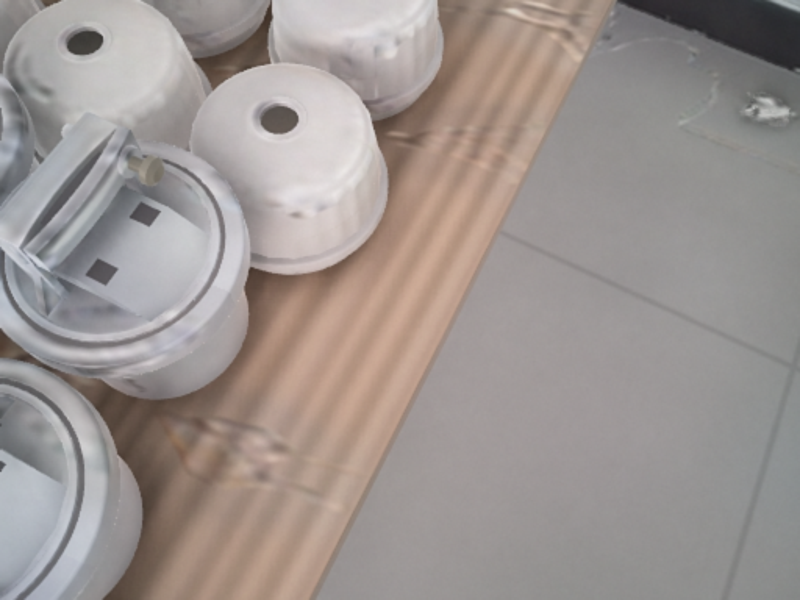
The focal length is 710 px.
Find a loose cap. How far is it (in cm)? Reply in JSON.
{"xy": [316, 185], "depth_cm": 15.4}
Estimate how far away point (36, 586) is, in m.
0.11
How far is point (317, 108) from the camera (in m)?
0.16
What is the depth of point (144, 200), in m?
0.14
